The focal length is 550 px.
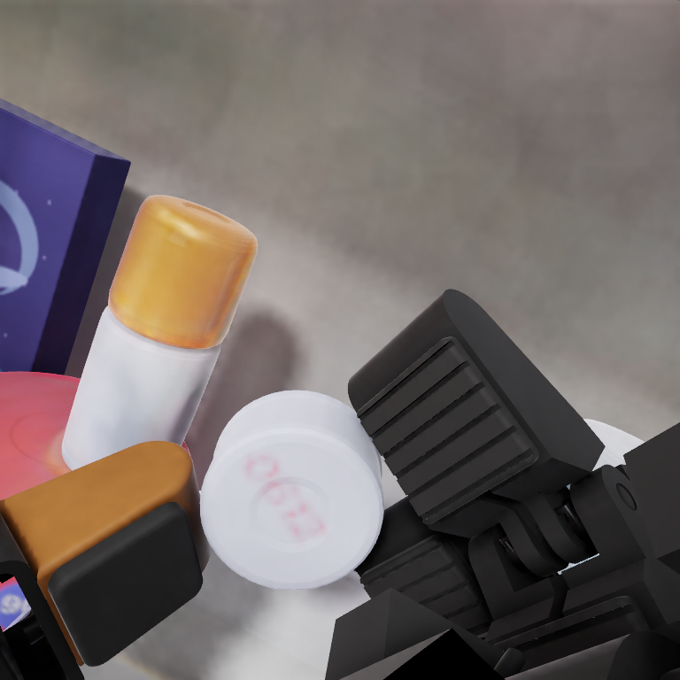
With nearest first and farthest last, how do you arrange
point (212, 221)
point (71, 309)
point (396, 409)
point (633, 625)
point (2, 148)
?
point (633, 625), point (396, 409), point (212, 221), point (2, 148), point (71, 309)

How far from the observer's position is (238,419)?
10.3 cm

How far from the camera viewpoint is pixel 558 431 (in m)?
0.076

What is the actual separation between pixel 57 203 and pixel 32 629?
0.174 meters

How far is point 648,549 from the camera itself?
0.224ft

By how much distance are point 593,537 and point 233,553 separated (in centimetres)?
5.8

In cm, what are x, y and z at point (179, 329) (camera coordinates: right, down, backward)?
(-4.9, -0.3, -16.5)

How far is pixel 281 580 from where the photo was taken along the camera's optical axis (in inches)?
3.80

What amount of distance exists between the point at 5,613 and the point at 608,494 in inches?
6.99

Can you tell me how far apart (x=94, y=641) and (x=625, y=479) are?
3.26 inches

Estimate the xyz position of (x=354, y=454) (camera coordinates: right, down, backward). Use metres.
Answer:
(0.002, 0.019, -0.091)

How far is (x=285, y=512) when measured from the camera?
0.306 ft

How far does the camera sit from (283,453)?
9.0 centimetres

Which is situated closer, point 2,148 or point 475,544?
point 475,544

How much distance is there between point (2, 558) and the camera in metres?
0.072

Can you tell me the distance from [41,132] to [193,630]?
18.4cm

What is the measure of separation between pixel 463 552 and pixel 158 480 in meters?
0.053

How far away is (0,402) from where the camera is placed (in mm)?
200

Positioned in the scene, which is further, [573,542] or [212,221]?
[212,221]

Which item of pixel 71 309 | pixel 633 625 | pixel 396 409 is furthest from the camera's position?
pixel 71 309

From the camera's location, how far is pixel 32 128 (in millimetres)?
207

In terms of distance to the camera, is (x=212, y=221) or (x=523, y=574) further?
(x=212, y=221)

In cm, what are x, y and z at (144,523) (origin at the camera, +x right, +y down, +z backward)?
(-3.0, 2.8, -8.5)
